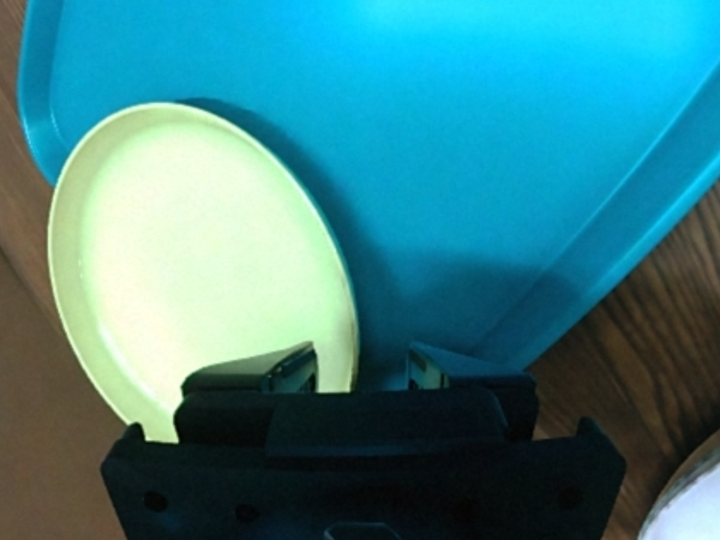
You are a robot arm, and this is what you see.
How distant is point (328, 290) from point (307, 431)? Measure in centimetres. 11.8
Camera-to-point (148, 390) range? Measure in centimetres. 26.7
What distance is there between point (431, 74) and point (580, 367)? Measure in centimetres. 12.1
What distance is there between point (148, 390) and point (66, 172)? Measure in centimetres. 13.0
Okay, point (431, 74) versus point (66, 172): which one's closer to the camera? point (431, 74)
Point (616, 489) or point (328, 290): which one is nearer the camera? point (616, 489)
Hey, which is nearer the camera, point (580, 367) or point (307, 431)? point (307, 431)
